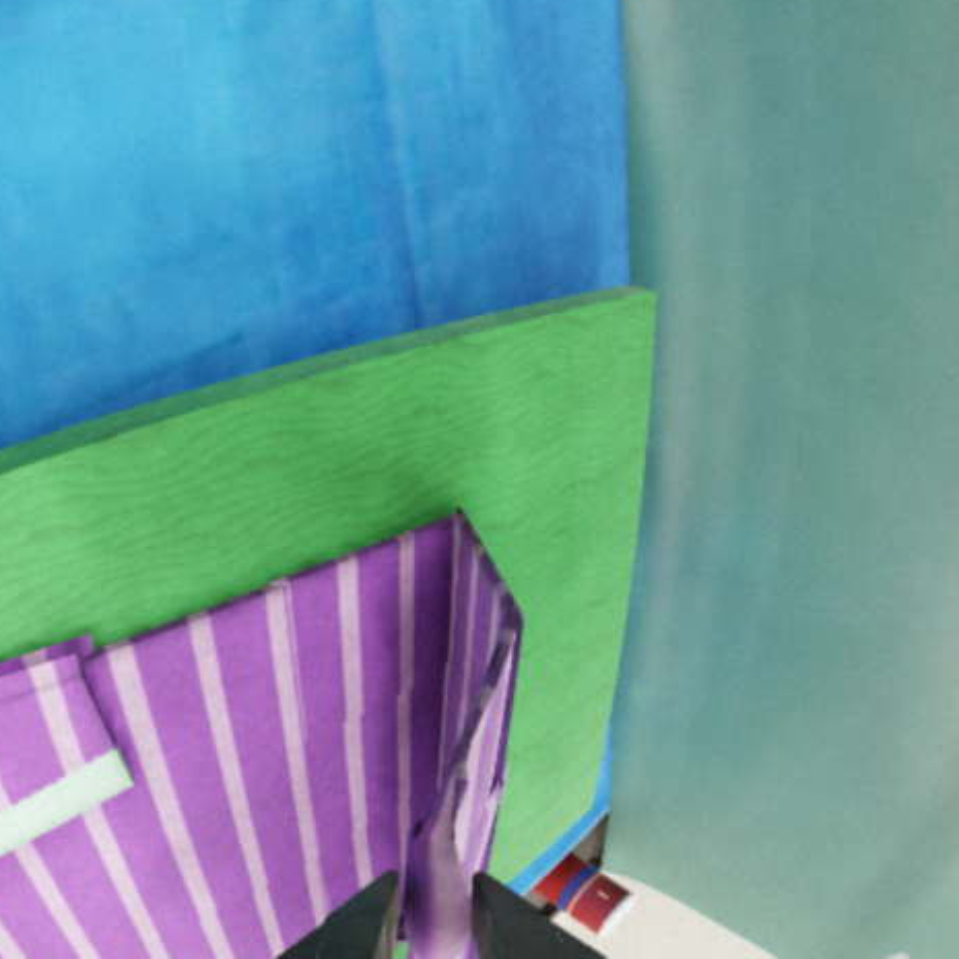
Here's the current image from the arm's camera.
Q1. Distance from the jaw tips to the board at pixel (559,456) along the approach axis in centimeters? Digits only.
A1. 14.6

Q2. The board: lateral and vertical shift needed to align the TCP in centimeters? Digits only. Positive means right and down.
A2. [+6.0, -12.1]

